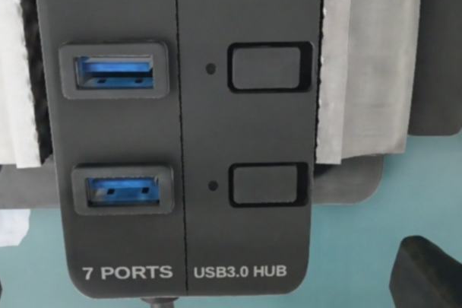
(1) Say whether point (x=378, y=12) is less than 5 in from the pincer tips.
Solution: yes
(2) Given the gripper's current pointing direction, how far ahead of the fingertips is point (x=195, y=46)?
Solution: 14 mm
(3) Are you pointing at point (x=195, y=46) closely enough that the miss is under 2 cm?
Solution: no
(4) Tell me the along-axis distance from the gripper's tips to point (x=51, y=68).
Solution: 13 mm
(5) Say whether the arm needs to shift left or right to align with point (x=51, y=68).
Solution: left
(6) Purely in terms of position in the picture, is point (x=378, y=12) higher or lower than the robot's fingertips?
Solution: higher
